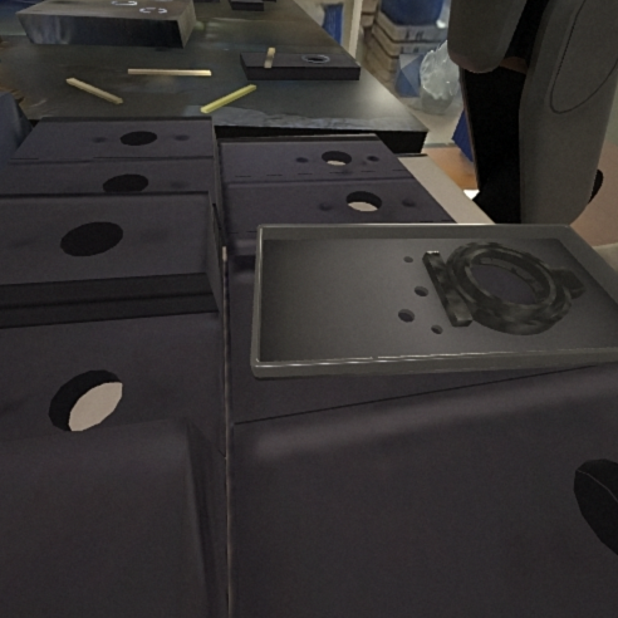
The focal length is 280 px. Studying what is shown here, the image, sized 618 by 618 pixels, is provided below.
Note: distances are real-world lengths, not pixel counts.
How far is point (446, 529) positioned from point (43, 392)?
10.8 centimetres

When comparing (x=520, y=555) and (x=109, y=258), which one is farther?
(x=109, y=258)

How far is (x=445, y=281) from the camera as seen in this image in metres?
0.082

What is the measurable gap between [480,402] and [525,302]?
1.62 inches

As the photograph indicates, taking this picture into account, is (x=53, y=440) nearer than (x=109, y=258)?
Yes

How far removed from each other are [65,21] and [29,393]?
40.3cm

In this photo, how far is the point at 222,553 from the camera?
5.9 cm

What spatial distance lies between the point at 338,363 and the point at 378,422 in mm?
16

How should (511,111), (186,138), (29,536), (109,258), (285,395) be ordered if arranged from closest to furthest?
(29,536) < (285,395) < (109,258) < (186,138) < (511,111)

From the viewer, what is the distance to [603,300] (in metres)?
0.085

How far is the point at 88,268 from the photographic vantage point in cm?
8.9

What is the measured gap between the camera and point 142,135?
17.1 cm

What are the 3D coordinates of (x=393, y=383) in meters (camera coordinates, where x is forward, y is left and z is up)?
(0.065, -0.020, -0.019)

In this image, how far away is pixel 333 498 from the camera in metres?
0.049

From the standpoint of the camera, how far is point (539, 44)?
430 millimetres

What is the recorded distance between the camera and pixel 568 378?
0.068 metres

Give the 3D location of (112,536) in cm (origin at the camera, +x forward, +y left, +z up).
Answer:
(3.8, 2.9, -3.4)

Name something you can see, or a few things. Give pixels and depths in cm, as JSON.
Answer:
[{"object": "lock case plate", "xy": [308, 319], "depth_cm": 7.5}]
